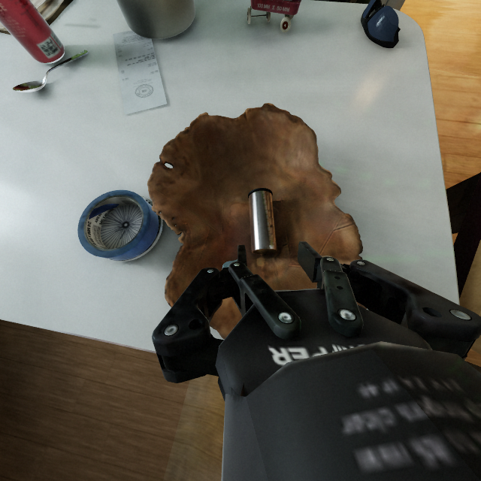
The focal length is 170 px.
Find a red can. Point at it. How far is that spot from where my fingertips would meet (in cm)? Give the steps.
Where the fingertips would meet: pixel (272, 251), depth ≈ 17.1 cm
Red can: pixel (15, 22), depth ≈ 29.9 cm
Ahead = object depth − fingertip depth = 29.9 − 17.1 = 12.8 cm
Right of the fingertips ≈ -42.3 cm
Down from the fingertips ≈ -39.0 cm
Distance = √(ahead² + right² + down²) = √(12.8² + (-42.3)² + (-39.0)²) = 58.9 cm
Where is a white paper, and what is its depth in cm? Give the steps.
Position in the image: (144, 94)
Opposite edges: (118, 74), (157, 65)
Apparent size = √((157 − 118)² + (74 − 65)²) = 40 px
Actual size ≈ 7.9 cm
Distance = focal length × actual size ÷ apparent size = 170 × 7.9 ÷ 40 = 33.6 cm
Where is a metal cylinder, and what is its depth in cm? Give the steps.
Position in the image: (265, 244)
Opposite edges: (259, 187), (264, 253)
Apparent size = √((264 − 259)² + (253 − 187)²) = 66 px
Actual size ≈ 8.5 cm
Distance = focal length × actual size ÷ apparent size = 170 × 8.5 ÷ 66 = 21.9 cm
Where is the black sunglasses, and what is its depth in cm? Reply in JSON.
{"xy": [378, 33], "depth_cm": 34.0}
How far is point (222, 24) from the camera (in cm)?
38.0
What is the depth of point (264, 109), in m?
0.247
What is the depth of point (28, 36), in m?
0.316
